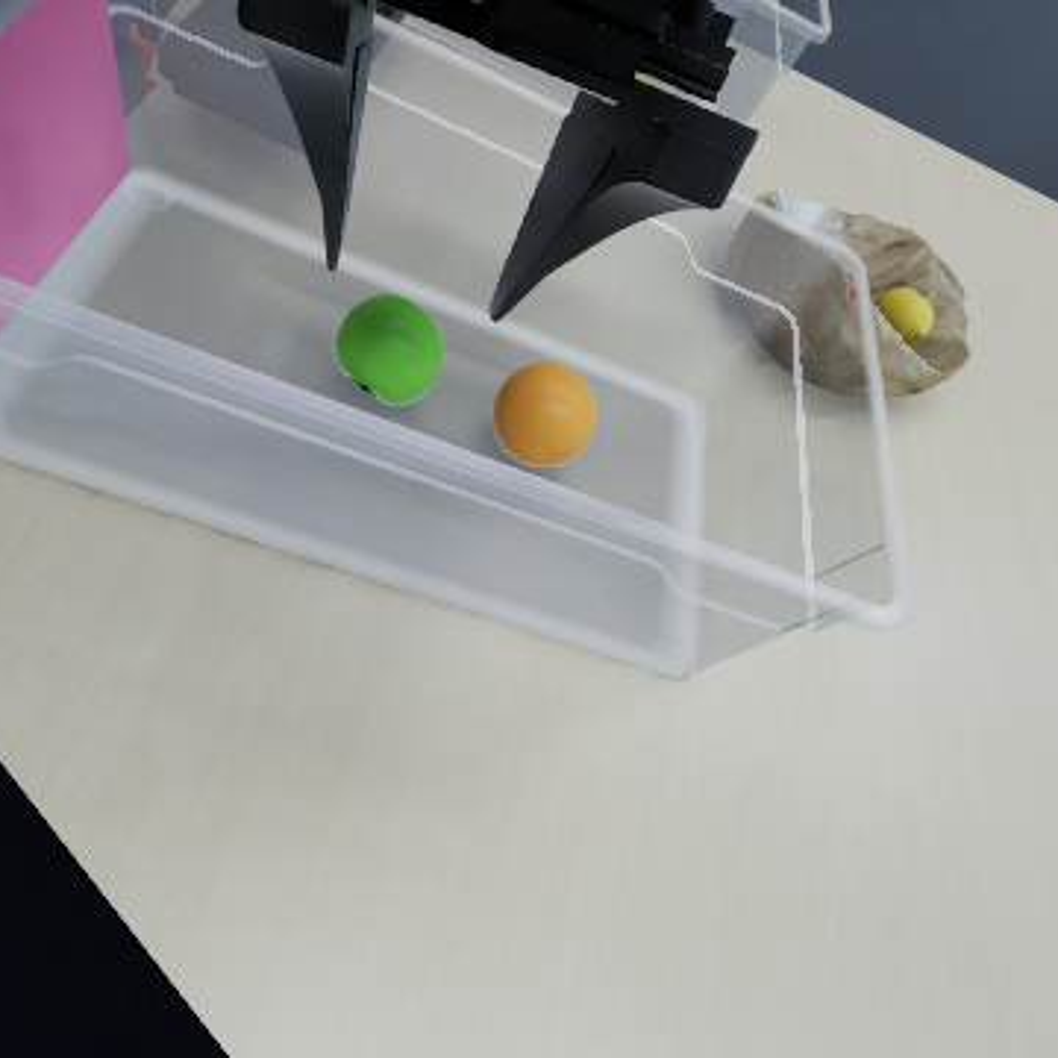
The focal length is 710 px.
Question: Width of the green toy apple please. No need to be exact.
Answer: Side to side, the width of the green toy apple is about 4 centimetres.

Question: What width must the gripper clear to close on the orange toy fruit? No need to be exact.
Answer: In reality, the orange toy fruit is 4 centimetres wide.

